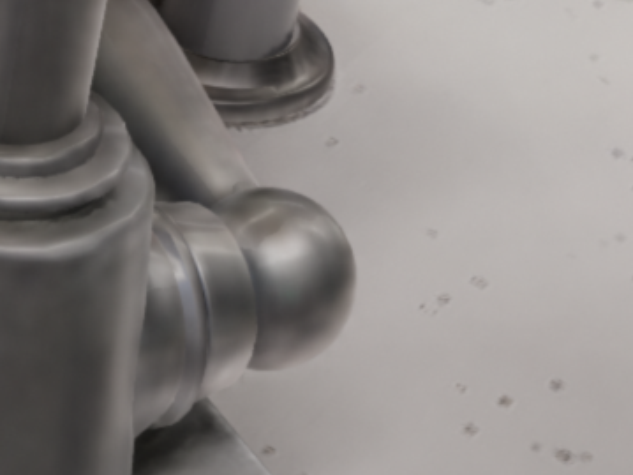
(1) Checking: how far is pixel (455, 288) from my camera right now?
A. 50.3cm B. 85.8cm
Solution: A. 50.3cm
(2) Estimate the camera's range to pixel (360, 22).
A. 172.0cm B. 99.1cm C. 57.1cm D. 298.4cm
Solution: C. 57.1cm
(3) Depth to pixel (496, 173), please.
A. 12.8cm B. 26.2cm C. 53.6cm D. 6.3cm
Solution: C. 53.6cm
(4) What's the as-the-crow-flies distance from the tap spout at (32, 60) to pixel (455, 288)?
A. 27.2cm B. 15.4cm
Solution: B. 15.4cm
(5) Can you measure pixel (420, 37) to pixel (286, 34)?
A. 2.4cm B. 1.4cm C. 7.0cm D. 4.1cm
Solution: D. 4.1cm
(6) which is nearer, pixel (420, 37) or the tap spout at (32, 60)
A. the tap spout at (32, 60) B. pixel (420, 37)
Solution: A. the tap spout at (32, 60)
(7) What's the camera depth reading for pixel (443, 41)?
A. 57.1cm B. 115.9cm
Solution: A. 57.1cm
